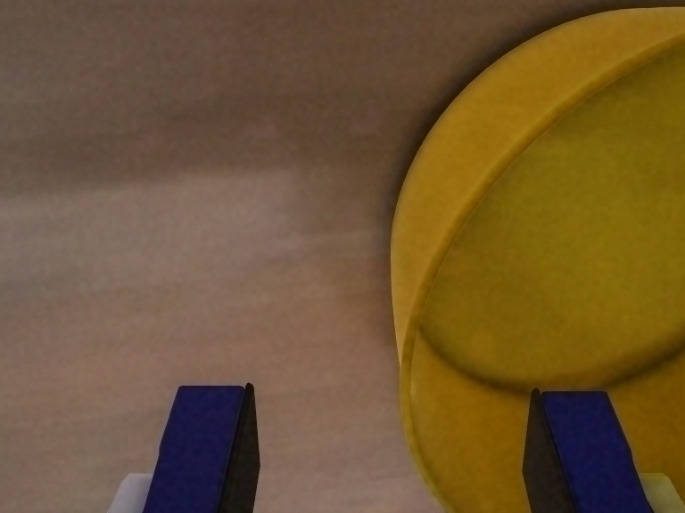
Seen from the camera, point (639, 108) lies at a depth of 7 inches.
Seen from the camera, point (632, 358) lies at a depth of 8 inches.
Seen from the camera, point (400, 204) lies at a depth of 7 inches.
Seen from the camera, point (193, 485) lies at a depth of 4 inches.
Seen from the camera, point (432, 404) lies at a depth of 7 inches.
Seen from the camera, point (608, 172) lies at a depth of 7 inches.
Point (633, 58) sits 5 inches from the camera.
